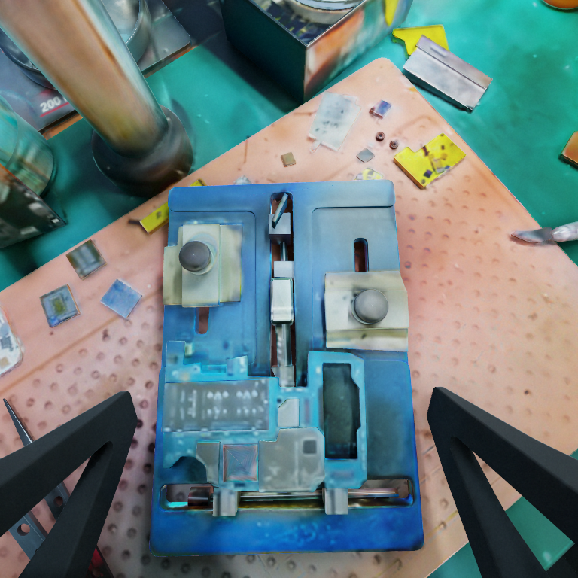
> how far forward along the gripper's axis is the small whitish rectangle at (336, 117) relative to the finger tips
~7.9cm
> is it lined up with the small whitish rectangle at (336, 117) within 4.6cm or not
No
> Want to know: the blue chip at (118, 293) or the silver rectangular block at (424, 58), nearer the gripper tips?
The blue chip
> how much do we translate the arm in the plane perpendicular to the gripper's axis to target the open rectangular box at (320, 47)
Right 1.6cm / up 11.3cm
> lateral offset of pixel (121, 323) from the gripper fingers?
Left 6.4cm
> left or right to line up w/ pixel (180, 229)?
Left
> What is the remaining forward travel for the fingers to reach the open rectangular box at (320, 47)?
~7.4cm
